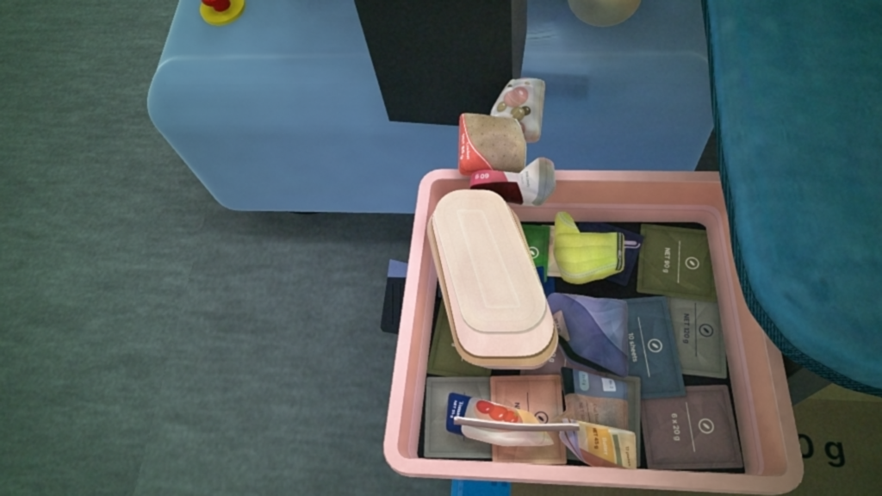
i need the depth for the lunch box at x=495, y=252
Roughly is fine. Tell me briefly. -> Roughly 21 inches from the viewpoint.
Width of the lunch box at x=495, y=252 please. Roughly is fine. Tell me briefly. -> About 3 inches.
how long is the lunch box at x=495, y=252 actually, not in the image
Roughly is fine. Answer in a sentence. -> It's 6 inches long.
